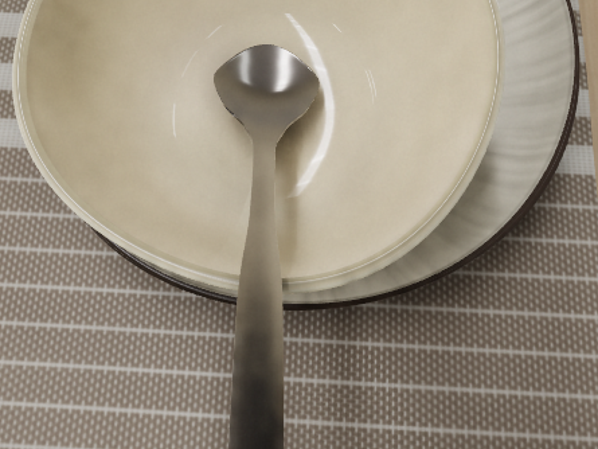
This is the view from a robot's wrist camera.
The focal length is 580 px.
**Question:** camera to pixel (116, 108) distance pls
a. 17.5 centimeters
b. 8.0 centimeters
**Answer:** a

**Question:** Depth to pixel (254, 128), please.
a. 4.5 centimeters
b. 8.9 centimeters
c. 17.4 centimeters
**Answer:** c

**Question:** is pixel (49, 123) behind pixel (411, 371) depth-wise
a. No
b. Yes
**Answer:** a

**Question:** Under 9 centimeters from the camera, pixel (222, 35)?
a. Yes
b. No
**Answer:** b

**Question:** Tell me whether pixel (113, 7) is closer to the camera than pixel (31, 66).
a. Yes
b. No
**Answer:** b

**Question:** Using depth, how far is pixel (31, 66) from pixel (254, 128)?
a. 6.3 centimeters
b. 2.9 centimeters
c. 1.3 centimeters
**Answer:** a

